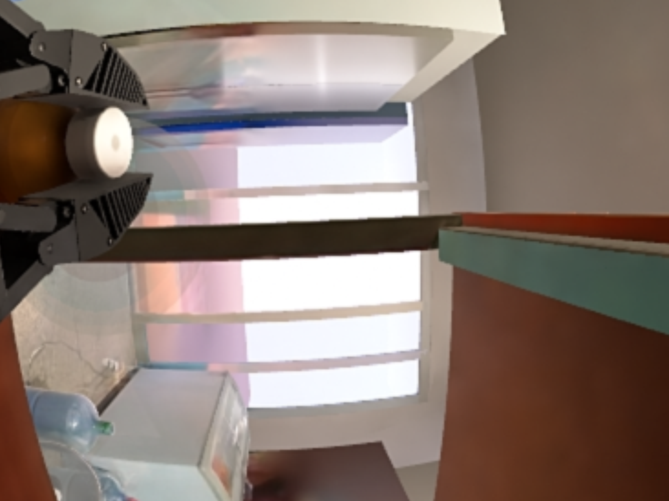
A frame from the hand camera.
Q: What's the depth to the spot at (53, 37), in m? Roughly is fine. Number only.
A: 0.09
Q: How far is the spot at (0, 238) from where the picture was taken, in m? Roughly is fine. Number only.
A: 0.10
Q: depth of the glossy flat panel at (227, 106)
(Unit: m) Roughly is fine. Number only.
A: 1.82
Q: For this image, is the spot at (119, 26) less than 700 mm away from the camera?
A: No
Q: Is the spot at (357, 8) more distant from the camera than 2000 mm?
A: No
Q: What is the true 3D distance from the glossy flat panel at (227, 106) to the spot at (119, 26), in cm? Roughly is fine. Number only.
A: 90
